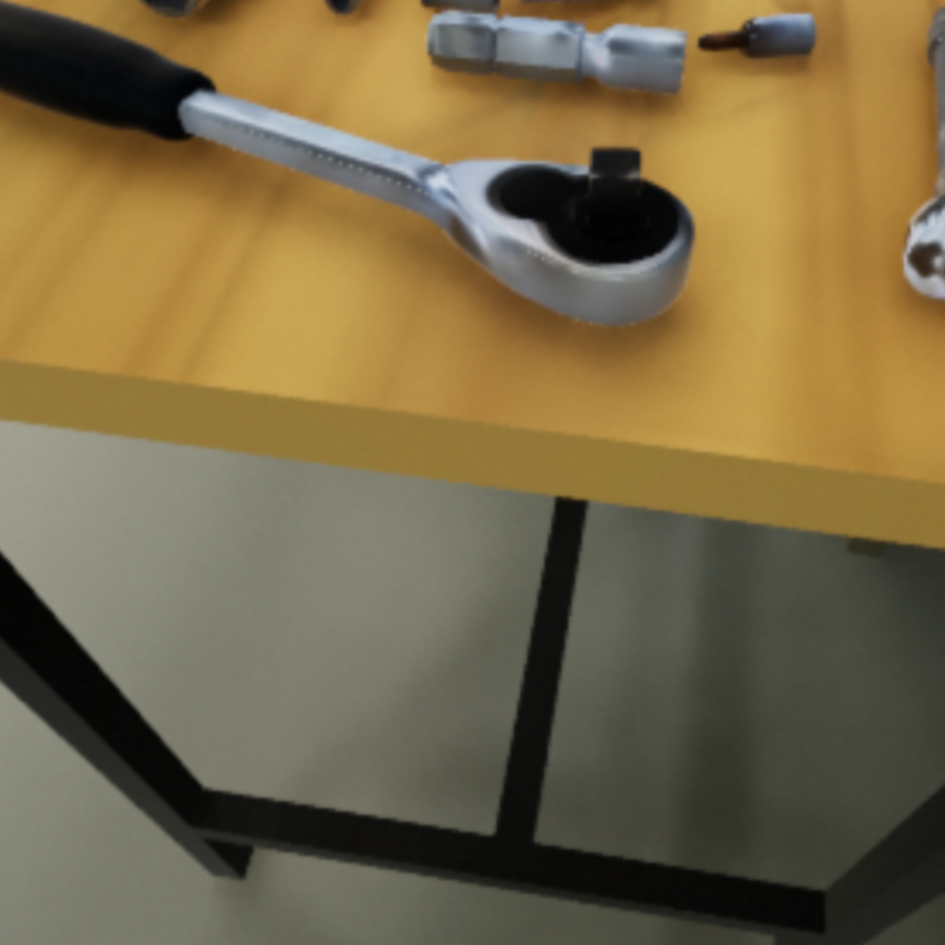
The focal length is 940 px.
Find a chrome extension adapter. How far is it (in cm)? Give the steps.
Position in the image: (528, 46)
Endpoints: (428, 38), (683, 63)
Apparent size = √((683 - 428)² + (63 - 38)²) = 256 px
True size ≈ 7.9 cm
Distance from the camera = focal length · true size / apparent size = 940 · 7.9 / 256 = 29.0 cm
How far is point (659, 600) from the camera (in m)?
1.029
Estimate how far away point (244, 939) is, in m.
0.824
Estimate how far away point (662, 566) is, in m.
1.055
